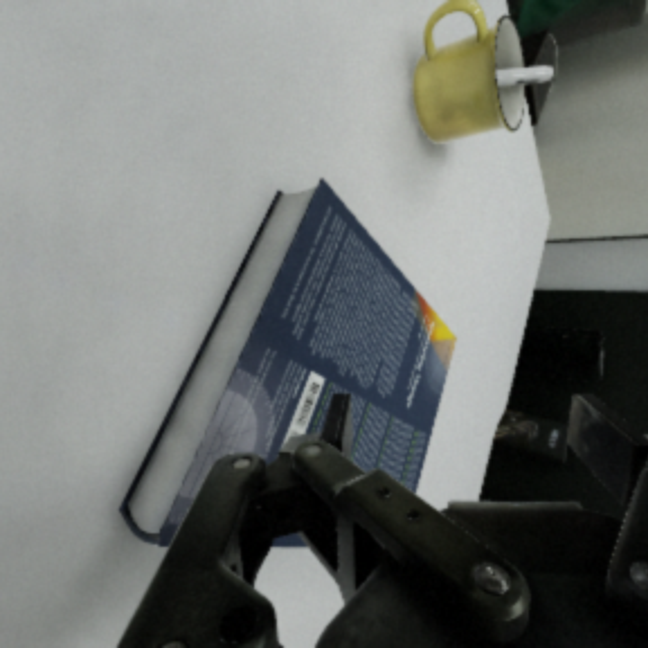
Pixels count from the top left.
**Where is the white marker near (514, 79) relative to my fingertips, in my own frame, in inches? Roughly is fine.**
right: 4 inches; up: 8 inches; forward: 11 inches

**Work out where to send the fingers, relative to themselves, to reach point (154, 334). In inches, please. Roughly is fine.**
left: 6 inches; up: 1 inch; forward: 2 inches

**Should you shift left or right to be lined up with point (104, 311)?**
left

**how far from the yellow mug near (451, 77) are the gripper tips right now
In inches, please. Roughly is fine.**
13 inches

